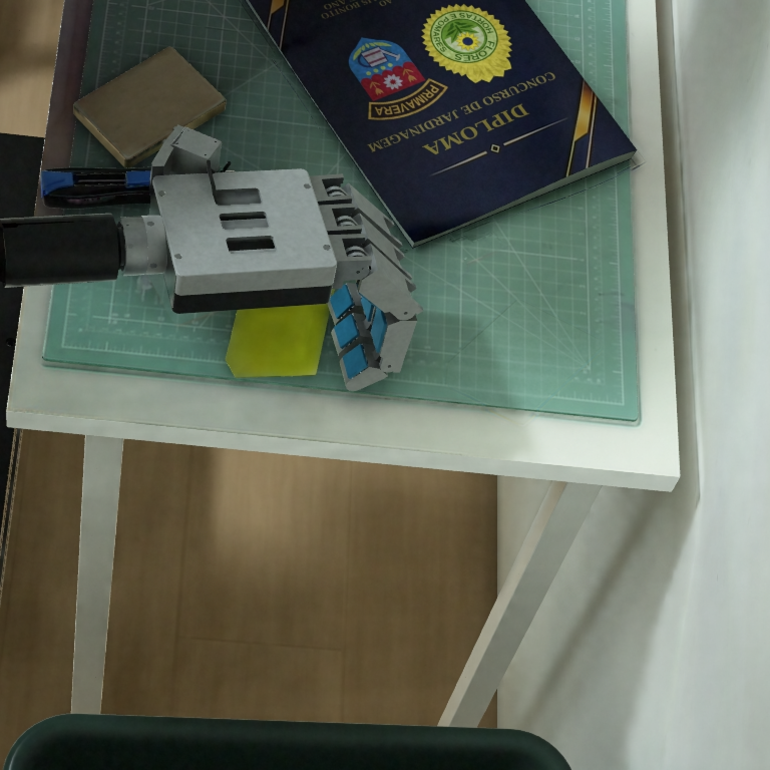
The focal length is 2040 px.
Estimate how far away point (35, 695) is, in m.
2.247
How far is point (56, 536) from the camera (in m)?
2.348
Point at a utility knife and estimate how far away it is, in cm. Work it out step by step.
Pixel: (61, 195)
Edges: (96, 167), (96, 207)
Span in pixels = 207 - 167 = 40 px
True span ≈ 3.2 cm
Depth = focal length * true span / span in pixels = 2040 * 3.2 / 40 = 163.2 cm
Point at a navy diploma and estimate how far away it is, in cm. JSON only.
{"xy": [455, 79], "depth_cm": 171.2}
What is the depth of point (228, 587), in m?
2.350
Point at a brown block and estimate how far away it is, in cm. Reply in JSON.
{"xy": [129, 133], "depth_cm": 162.6}
